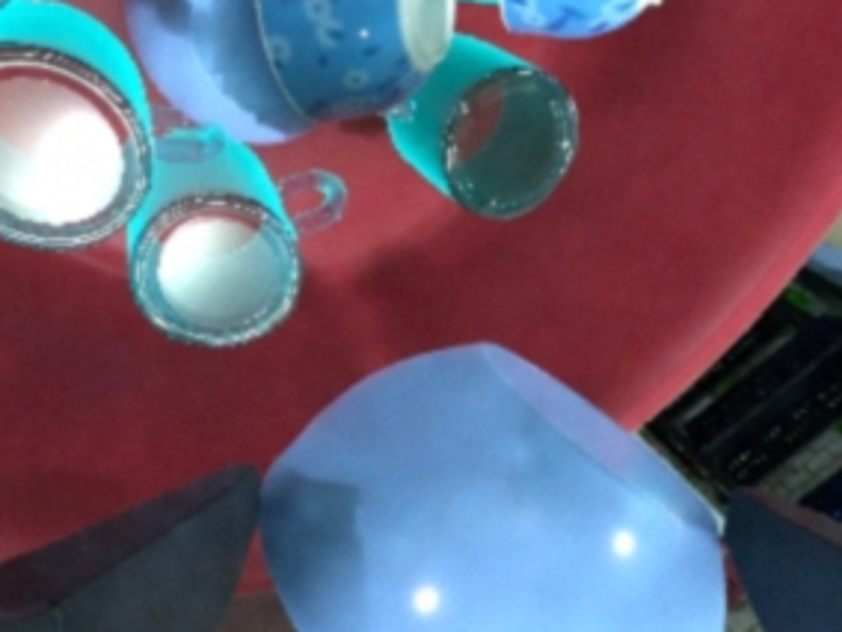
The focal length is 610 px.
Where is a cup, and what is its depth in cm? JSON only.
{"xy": [472, 152], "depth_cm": 24.8}
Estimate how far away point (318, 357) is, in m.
0.31
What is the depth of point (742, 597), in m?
1.27
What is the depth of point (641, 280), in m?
0.28
